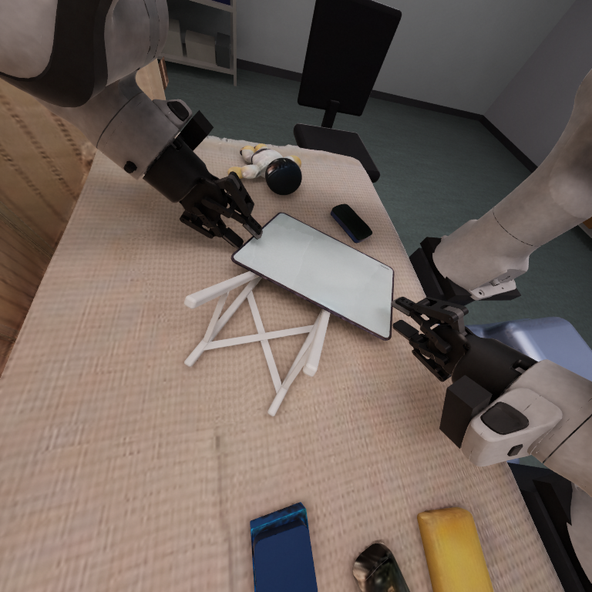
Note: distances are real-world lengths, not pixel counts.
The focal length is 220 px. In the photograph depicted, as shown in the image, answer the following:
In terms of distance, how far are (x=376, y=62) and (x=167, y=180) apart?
158.5 cm

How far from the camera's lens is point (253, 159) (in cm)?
54.4

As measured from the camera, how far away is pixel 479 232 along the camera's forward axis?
0.454 metres

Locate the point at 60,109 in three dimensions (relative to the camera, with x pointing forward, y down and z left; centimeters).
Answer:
(23.1, -19.3, 24.3)

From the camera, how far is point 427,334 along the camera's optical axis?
30.7cm

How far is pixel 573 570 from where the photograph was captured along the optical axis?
12.56 inches

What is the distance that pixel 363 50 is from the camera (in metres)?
1.170

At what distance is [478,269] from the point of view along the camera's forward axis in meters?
0.474

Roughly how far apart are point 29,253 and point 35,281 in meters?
0.154

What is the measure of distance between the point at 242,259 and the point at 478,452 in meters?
0.373

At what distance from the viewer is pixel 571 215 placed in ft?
1.150

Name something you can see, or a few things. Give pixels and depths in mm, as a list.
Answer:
- black block (356, 225): 539 mm
- white board (291, 250): 439 mm
- folding stand (313, 350): 245 mm
- yellow sponge (449, 526): 290 mm
- doll (277, 171): 501 mm
- blue box (287, 536): 238 mm

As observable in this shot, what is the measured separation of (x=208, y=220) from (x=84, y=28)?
23.1cm

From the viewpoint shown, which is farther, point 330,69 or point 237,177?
point 330,69

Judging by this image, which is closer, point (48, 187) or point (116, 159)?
point (116, 159)

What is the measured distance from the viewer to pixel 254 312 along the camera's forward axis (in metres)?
0.390

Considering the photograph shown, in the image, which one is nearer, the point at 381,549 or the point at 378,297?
the point at 381,549

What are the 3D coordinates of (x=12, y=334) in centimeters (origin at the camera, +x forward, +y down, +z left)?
(36.3, 6.3, 46.0)
